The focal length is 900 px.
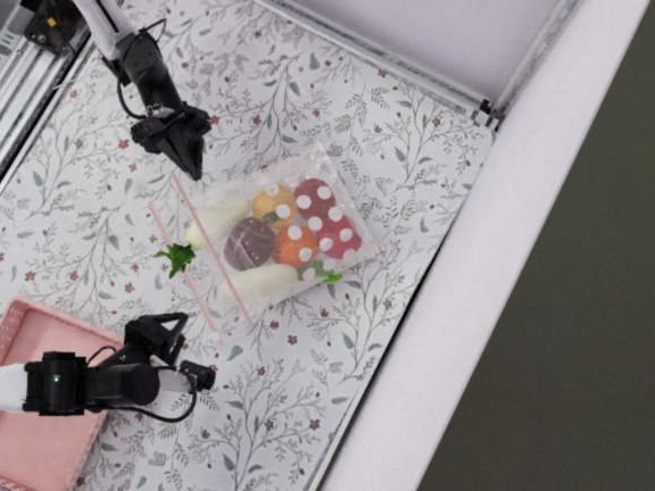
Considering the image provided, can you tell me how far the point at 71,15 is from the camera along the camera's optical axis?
160.0 cm

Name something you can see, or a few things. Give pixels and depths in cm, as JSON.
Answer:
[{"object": "white long vegetable", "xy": [179, 258], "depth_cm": 140.7}, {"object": "clear plastic bag", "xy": [297, 189], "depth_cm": 146.3}]

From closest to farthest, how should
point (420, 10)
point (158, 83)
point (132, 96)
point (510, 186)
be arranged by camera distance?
1. point (510, 186)
2. point (158, 83)
3. point (420, 10)
4. point (132, 96)

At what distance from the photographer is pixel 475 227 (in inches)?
43.87

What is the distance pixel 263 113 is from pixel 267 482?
640 mm

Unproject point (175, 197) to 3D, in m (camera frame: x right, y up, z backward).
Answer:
(-0.265, 0.084, -1.574)

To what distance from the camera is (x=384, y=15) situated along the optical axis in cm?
157.6

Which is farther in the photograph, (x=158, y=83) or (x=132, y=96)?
(x=132, y=96)

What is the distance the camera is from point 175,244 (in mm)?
1413

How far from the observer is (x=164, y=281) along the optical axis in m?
1.545

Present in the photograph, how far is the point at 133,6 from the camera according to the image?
163.9 cm

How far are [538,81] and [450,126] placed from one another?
32.9 cm

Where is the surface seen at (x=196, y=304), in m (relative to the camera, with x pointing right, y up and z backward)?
(-0.224, -0.100, -1.539)

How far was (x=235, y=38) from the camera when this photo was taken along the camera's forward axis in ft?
5.355

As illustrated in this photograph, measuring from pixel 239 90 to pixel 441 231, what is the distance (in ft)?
1.447

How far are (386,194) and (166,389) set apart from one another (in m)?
0.523

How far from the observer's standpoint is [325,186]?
148.0 centimetres
